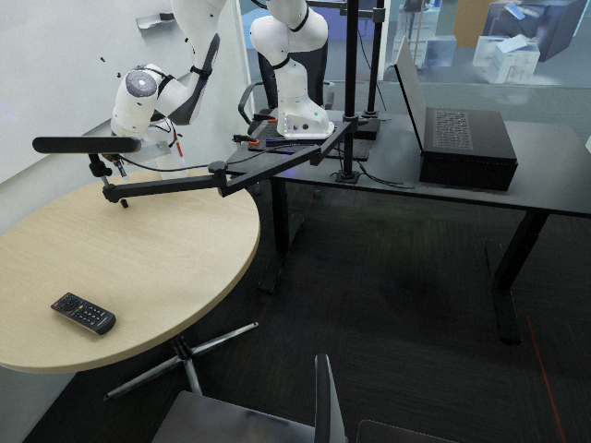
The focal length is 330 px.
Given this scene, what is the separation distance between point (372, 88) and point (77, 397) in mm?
1704

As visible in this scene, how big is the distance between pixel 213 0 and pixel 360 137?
2.288 feet

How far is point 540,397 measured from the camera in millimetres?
1190

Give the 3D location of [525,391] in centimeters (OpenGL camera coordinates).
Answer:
(83.1, -61.5, -120.8)

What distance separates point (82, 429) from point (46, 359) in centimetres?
76.7

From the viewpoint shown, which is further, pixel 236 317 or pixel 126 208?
pixel 236 317

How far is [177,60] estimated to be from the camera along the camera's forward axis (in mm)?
1675

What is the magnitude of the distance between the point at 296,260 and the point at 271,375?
2.046 ft

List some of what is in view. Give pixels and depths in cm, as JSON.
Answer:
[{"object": "black desk", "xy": [369, 142], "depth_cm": 125.4}, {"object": "black remote control", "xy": [83, 307], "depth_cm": 72.6}, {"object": "laptop computer", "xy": [463, 130], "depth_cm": 106.0}]

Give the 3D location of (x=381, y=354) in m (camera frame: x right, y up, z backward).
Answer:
(0.348, -0.538, -1.349)

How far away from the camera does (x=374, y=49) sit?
4.293ft

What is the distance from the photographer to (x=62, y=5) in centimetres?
108.2

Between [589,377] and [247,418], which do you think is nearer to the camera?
[247,418]

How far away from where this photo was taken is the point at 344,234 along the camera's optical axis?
1.92 metres

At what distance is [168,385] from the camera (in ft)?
4.29

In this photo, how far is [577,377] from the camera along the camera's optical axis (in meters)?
1.24

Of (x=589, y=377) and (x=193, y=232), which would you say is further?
(x=589, y=377)

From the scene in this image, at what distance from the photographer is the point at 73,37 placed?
3.713 ft
